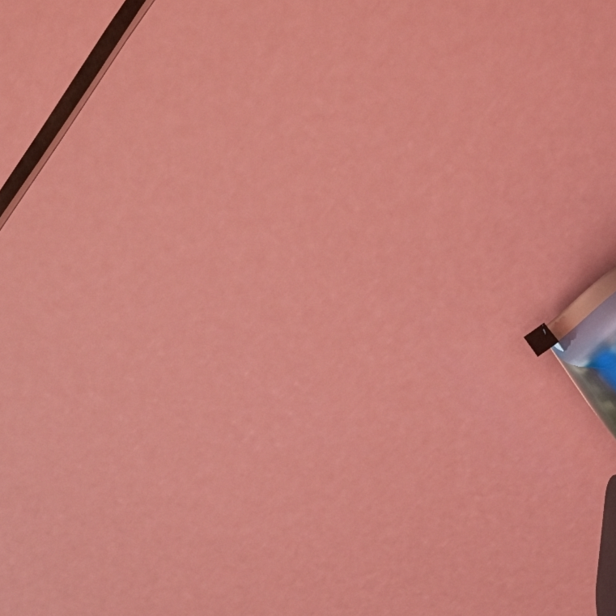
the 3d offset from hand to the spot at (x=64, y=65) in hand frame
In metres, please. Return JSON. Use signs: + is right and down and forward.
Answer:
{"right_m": -0.054, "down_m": -0.051, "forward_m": 0.136}
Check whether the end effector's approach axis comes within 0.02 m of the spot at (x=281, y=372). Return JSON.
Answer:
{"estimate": false}
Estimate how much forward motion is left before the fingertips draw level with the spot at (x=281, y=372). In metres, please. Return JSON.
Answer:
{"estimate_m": 0.149}
